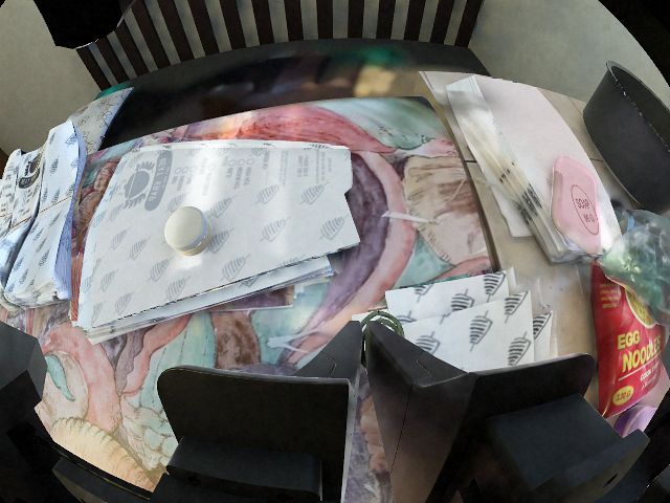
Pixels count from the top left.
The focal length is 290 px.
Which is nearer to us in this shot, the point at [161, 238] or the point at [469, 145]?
The point at [161, 238].
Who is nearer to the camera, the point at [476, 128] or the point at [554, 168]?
The point at [554, 168].
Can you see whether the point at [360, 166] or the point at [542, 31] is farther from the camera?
The point at [542, 31].
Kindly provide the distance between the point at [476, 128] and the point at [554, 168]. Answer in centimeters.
9.8 cm.
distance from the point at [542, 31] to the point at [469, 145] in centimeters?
97.2 cm.
